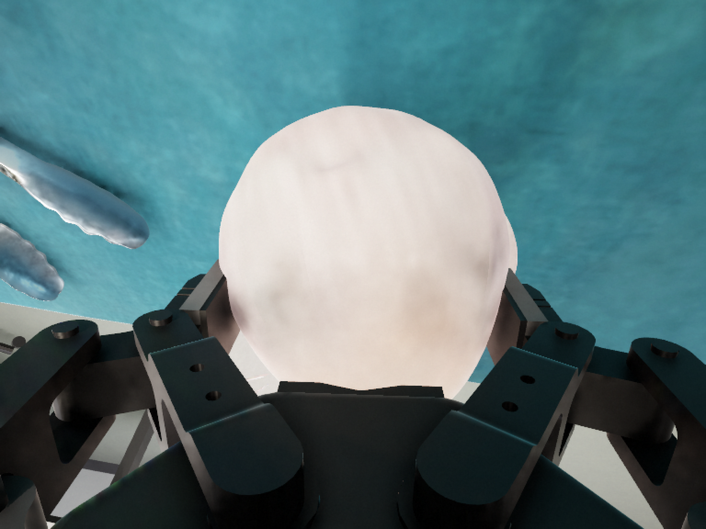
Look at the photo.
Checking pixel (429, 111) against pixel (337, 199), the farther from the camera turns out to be pixel (429, 111).
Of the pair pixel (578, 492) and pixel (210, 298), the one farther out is pixel (210, 298).
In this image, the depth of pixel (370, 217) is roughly 108 mm.
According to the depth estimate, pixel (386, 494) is 66 mm from the camera.
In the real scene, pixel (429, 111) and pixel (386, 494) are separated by 196 mm, point to point.
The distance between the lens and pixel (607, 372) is 102 mm.
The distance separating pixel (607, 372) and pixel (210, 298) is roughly 93 mm.
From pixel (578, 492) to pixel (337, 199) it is 74 mm.
